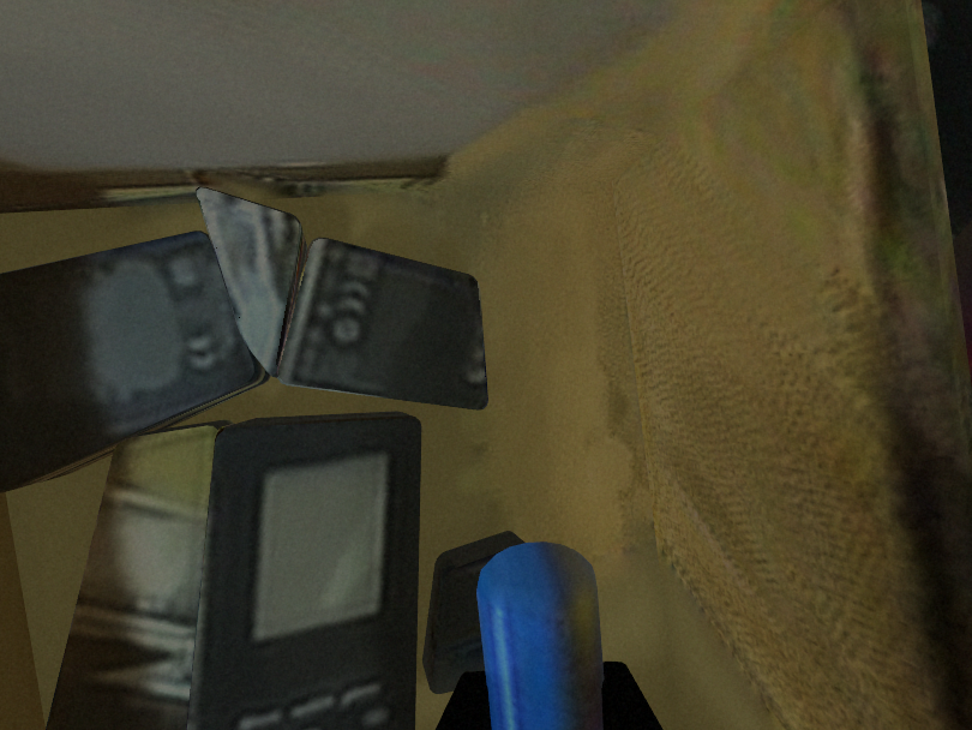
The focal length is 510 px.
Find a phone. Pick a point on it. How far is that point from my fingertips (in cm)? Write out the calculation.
Where the fingertips would meet: pixel (544, 688), depth ≈ 9.1 cm
Phone: pixel (161, 351), depth ≈ 12.2 cm
Ahead = object depth - fingertip depth = 12.2 - 9.1 = 3.1 cm
Right of the fingertips ≈ -8.8 cm
Down from the fingertips ≈ -6.1 cm
Distance = √(ahead² + right² + down²) = √(3.1² + (-8.8)² + (-6.1)²) = 11.1 cm
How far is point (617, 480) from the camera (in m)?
0.181
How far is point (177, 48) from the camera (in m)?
0.084
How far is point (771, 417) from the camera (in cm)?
12.5
